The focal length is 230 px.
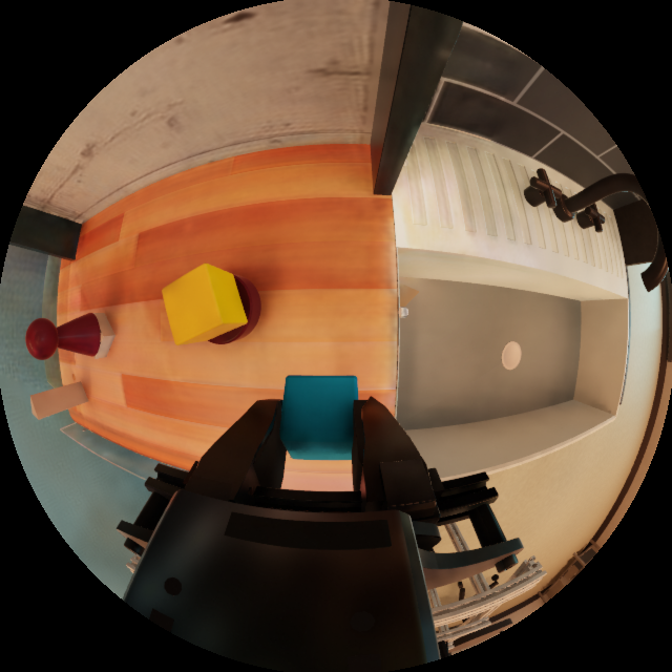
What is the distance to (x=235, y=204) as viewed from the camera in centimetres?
13.1

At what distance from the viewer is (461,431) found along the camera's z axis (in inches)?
8.39

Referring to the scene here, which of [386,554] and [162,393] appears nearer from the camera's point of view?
[386,554]

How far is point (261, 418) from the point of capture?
70 mm

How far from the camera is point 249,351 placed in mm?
136

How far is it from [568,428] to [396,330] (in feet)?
0.83

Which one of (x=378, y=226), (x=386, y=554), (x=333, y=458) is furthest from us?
(x=378, y=226)

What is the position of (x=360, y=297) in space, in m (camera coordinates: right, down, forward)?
(0.014, -0.022, 0.133)

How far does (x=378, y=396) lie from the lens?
5.35 inches

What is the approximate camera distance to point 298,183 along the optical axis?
129 millimetres

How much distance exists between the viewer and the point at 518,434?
0.18 m

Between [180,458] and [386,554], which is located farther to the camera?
[180,458]

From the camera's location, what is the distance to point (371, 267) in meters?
0.13

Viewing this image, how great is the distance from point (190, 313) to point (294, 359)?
6.6 cm

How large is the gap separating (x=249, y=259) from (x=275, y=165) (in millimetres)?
72

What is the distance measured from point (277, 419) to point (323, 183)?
138 mm

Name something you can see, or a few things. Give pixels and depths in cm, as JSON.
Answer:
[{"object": "tall beige block", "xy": [79, 396], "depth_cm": 13.5}, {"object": "dark red pawn", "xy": [83, 329], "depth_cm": 10.8}, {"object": "blue block", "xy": [324, 417], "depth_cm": 8.0}, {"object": "yellow block", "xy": [189, 296], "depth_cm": 8.9}]

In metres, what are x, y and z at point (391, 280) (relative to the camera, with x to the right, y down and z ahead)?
(0.032, -0.032, 0.132)
